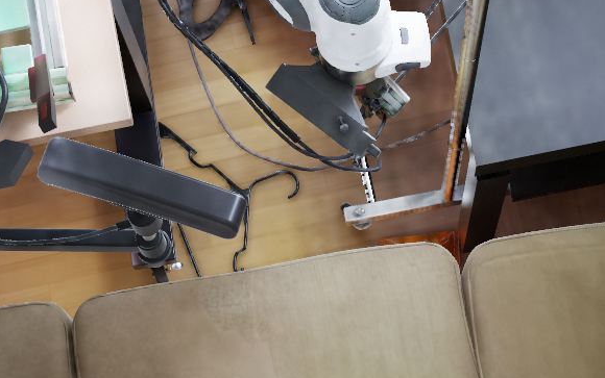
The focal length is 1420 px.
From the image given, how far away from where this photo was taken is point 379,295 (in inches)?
79.27

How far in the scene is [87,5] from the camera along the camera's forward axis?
1.877m

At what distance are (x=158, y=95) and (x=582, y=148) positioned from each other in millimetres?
871

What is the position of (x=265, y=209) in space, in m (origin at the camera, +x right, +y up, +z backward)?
(-0.066, -0.037, -2.541)

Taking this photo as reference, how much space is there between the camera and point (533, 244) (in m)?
2.016

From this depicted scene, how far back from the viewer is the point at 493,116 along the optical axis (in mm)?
2092

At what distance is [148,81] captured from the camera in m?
2.519

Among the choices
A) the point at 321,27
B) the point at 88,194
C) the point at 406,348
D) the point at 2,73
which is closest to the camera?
the point at 88,194

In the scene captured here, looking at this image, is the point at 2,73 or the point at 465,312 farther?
the point at 465,312

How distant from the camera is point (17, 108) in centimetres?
182.7

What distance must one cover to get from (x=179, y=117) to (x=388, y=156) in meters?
0.390

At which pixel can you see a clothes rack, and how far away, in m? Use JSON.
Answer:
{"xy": [367, 211], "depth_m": 2.397}

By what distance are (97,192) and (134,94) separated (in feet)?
4.181

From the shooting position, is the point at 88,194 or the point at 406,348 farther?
the point at 406,348

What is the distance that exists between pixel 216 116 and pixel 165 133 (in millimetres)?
99

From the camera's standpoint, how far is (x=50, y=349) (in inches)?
79.66

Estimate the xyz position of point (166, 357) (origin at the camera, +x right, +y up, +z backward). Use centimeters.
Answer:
(-19.1, -23.7, -199.6)

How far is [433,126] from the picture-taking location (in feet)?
8.443

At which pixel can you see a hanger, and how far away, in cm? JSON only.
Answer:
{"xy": [169, 133], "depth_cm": 259.1}
